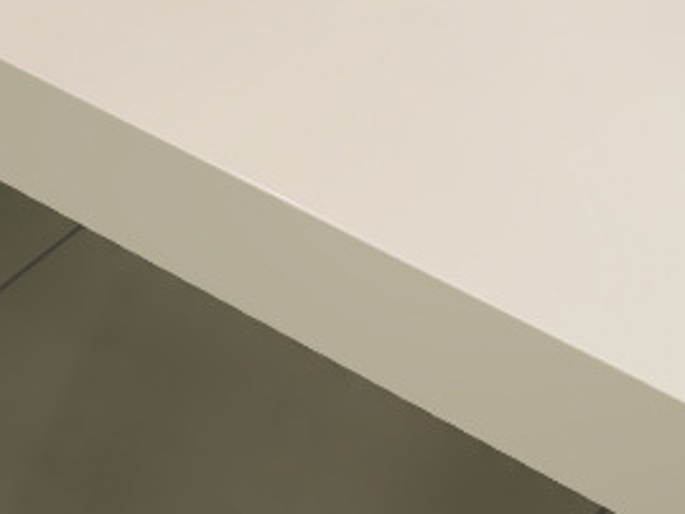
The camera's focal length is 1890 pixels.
[request] is pixel (161, 174) nearer to camera compared to pixel (235, 502)
[reply] Yes
[request] is pixel (148, 138) nearer to camera compared to pixel (197, 464)
[reply] Yes
[request] is pixel (294, 416) nearer to camera compared to pixel (182, 153)
[reply] No
